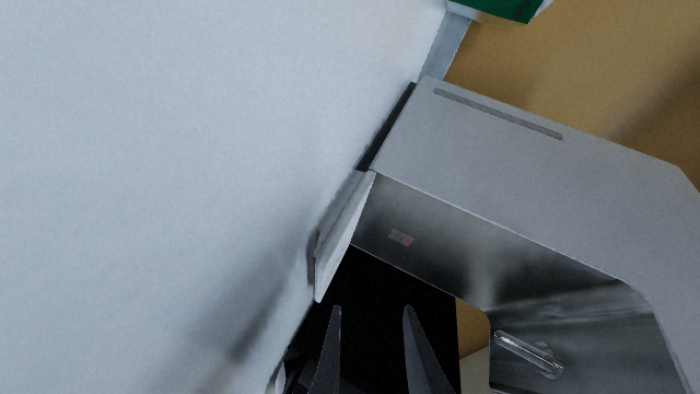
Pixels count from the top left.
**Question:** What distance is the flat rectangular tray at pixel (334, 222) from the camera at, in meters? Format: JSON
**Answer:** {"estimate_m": 0.16}

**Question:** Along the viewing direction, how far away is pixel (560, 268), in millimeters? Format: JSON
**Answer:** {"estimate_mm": 180}

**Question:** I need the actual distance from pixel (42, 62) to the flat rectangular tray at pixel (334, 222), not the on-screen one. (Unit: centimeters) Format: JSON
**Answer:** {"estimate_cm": 14}

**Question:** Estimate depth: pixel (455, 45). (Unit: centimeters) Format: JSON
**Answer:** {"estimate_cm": 40}

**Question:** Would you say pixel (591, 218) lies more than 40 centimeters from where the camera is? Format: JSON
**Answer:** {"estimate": false}

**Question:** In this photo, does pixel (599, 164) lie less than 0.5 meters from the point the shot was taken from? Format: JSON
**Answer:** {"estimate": true}

